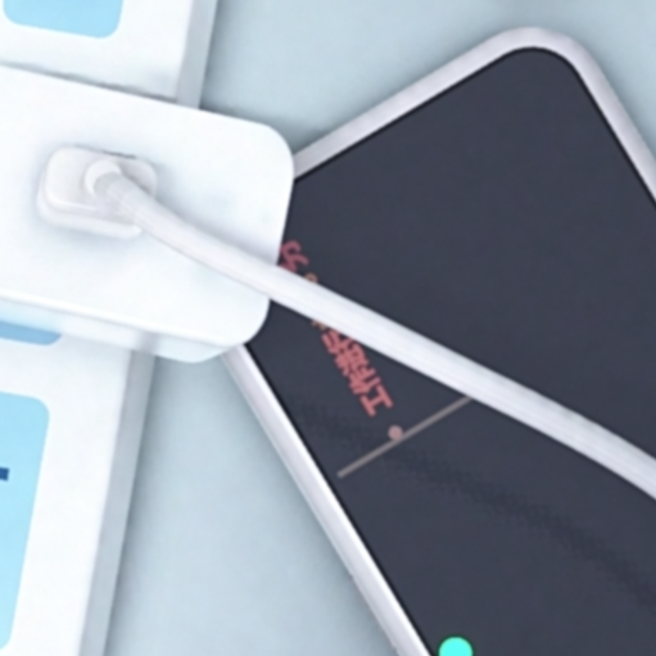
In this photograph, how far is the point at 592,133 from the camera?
2.053ft

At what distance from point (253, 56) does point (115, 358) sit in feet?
0.19

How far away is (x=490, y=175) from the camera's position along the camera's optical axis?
24.61 inches

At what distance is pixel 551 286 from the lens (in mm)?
624

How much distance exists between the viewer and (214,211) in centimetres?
56.5

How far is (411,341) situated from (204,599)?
123mm

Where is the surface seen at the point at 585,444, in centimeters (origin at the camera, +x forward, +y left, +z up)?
(53.4, -3.0, -1.3)

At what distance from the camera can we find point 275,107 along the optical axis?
2.118 ft

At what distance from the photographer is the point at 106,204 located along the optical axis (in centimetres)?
54.0

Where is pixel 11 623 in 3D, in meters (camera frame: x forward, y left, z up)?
(0.609, 0.042, -0.039)

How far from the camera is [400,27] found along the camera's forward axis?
0.65 meters

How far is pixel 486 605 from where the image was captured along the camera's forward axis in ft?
2.04

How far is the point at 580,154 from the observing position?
2.052 feet

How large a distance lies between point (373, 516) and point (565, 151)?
56mm

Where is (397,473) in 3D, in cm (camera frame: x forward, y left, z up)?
(62.2, -0.9, -2.0)
